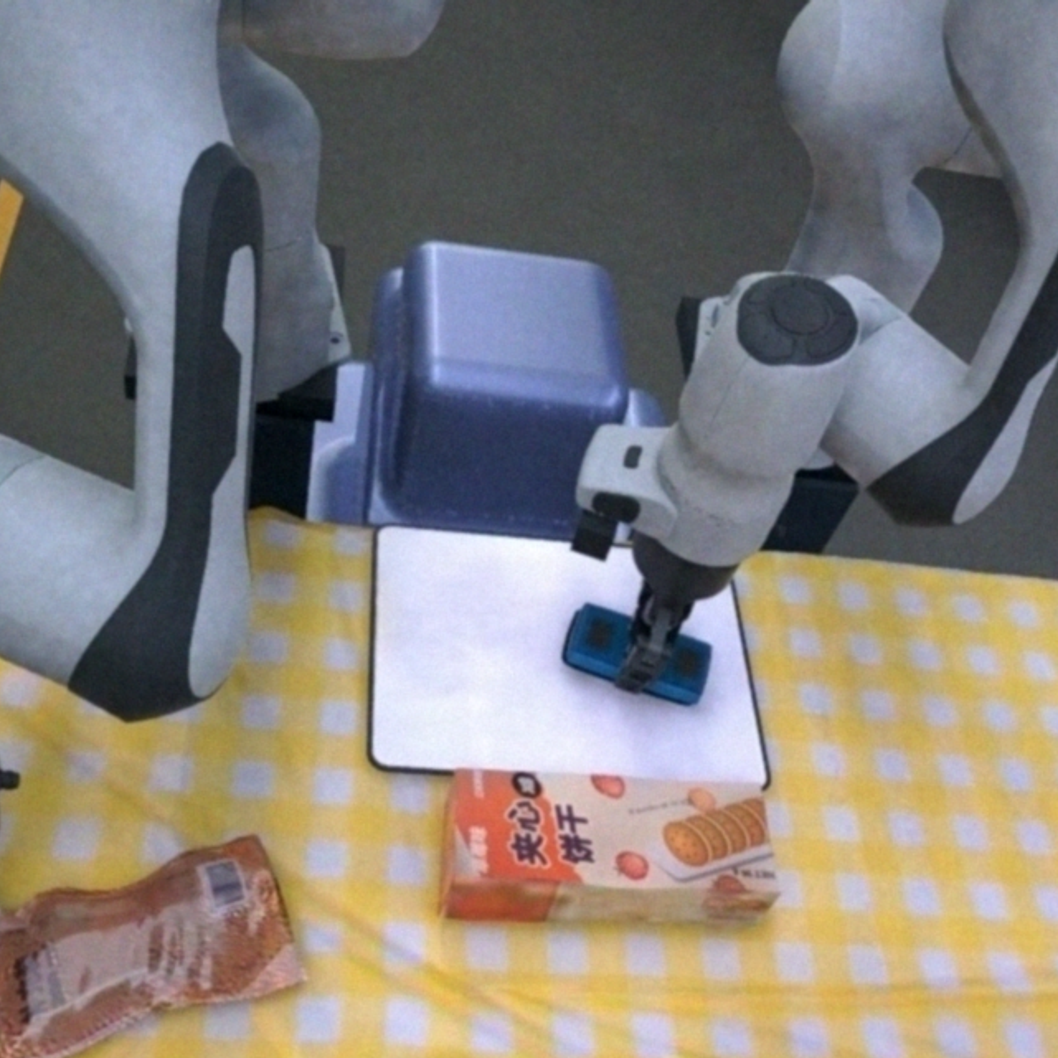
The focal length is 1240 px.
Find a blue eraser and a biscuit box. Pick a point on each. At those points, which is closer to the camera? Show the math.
Blue eraser: at (598, 654), depth: about 94.7 cm
Biscuit box: at (689, 865), depth: about 82.8 cm
Comparison: 82.8 < 94.7
Closer: biscuit box
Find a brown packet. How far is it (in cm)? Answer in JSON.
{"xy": [218, 902], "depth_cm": 78.3}
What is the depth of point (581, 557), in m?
1.029
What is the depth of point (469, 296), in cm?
115.0
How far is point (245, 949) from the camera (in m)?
0.771
